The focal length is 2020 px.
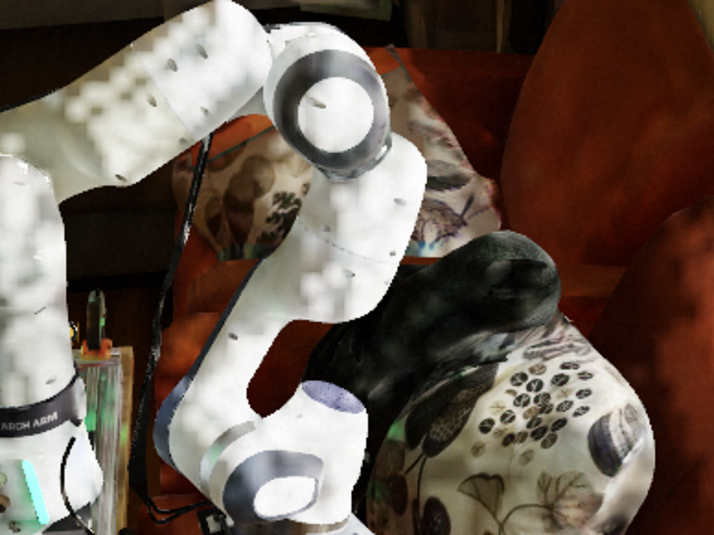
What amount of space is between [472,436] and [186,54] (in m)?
0.609

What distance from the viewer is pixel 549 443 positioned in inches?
83.60

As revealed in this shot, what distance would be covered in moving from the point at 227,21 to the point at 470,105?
55.35 inches

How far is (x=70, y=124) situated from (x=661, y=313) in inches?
31.65

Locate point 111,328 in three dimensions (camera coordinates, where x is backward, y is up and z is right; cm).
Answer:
(-380.1, -11.5, -46.3)

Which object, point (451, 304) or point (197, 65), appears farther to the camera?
point (451, 304)

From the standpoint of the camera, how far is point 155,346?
6.909ft

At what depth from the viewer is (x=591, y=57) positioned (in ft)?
9.531

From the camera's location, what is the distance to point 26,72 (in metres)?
3.754

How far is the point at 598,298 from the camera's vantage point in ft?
8.694

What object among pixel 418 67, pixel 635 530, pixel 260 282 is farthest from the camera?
pixel 418 67

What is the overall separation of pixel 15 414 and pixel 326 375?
0.477m

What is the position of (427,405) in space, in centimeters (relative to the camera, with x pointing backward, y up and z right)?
(-229.8, -15.8, 8.1)

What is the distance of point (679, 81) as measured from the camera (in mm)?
2676

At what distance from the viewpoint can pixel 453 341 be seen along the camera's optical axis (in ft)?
7.481

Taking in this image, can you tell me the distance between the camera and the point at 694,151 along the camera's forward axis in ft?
8.637

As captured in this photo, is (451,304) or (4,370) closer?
(4,370)
